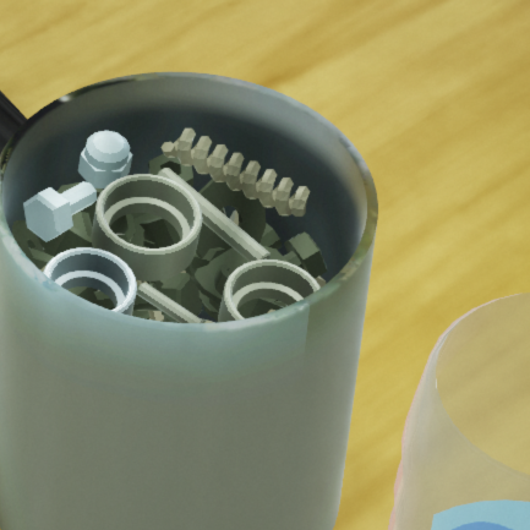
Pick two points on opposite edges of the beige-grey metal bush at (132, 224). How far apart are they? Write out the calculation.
Actual size ≈ 3.0 cm
Edges: (94, 217), (199, 238)
Size in pixels = √((199 − 94)² + (238 − 217)²) = 107 px
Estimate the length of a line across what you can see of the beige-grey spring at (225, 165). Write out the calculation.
Actual size ≈ 4.2 cm
Edges: (176, 140), (305, 207)
Size in pixels = √((305 − 176)² + (207 − 140)²) = 145 px
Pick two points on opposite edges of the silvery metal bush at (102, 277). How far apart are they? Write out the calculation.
Actual size ≈ 2.5 cm
Edges: (55, 256), (135, 292)
Size in pixels = √((135 − 55)² + (292 − 256)²) = 88 px
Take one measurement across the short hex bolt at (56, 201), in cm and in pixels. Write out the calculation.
Actual size ≈ 1.3 cm
Edges: (48, 187), (72, 226)
Size in pixels = √((72 − 48)² + (226 − 187)²) = 46 px
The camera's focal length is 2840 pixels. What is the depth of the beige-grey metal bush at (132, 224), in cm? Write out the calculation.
Depth = focal length × actual size ÷ size in pixels = 2840 × 3.0 ÷ 107 = 79.6 cm
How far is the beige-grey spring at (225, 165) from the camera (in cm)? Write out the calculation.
Depth = focal length × actual size ÷ size in pixels = 2840 × 4.2 ÷ 145 = 82.3 cm
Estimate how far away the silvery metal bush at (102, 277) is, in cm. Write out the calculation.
Depth = focal length × actual size ÷ size in pixels = 2840 × 2.5 ÷ 88 = 80.7 cm
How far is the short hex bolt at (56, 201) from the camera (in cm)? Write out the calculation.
Depth = focal length × actual size ÷ size in pixels = 2840 × 1.3 ÷ 46 = 80.3 cm
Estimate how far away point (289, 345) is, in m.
0.756
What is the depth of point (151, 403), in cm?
76.2
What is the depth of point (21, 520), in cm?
82.6
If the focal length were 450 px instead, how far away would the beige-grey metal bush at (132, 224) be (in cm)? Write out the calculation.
Depth = focal length × actual size ÷ size in pixels = 450 × 3.0 ÷ 107 = 12.6 cm
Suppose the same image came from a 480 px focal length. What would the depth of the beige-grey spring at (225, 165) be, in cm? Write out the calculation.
Depth = focal length × actual size ÷ size in pixels = 480 × 4.2 ÷ 145 = 13.9 cm
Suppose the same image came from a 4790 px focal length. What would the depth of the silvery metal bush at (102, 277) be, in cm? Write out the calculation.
Depth = focal length × actual size ÷ size in pixels = 4790 × 2.5 ÷ 88 = 136.1 cm
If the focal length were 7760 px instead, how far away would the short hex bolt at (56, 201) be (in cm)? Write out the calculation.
Depth = focal length × actual size ÷ size in pixels = 7760 × 1.3 ÷ 46 = 219.3 cm
